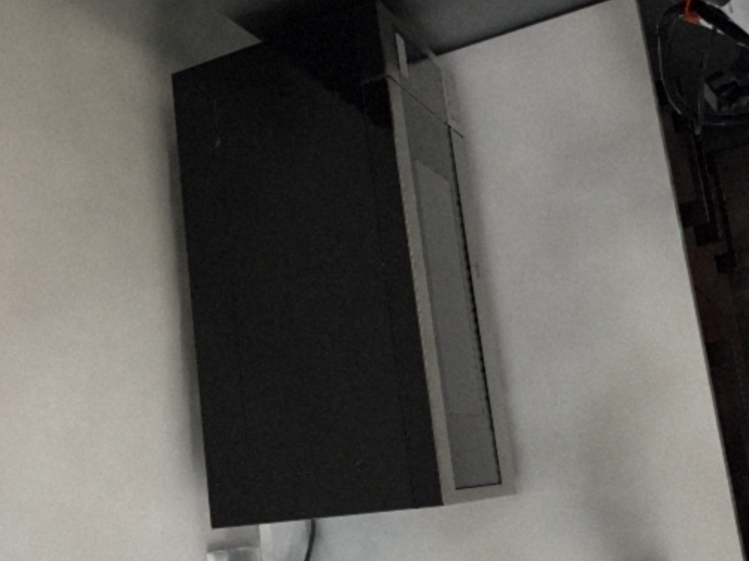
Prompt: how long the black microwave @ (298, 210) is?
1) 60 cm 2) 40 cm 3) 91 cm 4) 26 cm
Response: 1

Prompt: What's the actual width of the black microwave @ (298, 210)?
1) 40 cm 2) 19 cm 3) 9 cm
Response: 1

